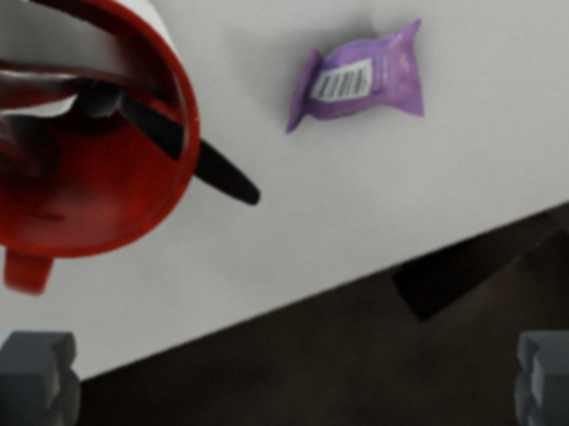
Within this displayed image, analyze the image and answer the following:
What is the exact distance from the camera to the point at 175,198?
0.290m

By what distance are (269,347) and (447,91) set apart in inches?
42.50

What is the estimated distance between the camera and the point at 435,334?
147.4 cm

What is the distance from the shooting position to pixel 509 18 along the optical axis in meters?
0.395

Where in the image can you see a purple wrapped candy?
(345, 75)

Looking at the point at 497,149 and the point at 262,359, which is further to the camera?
the point at 262,359

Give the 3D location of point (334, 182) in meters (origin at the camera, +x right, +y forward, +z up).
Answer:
(0.024, 0.416, 0.014)

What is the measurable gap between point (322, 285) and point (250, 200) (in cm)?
16.9

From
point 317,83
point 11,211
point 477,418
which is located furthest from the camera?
point 477,418

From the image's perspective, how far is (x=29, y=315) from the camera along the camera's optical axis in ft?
1.388

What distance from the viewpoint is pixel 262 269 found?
0.428 metres

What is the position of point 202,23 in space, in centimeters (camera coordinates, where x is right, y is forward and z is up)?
(-3.6, 38.0, 8.2)

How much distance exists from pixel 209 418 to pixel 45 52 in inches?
53.16

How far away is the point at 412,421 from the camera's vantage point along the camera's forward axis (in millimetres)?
1535

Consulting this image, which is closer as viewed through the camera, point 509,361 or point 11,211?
point 11,211

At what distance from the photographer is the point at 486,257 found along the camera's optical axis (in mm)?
1206

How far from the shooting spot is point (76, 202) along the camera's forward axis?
32.4cm

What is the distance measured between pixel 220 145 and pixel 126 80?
0.153m

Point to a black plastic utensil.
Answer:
(168, 131)
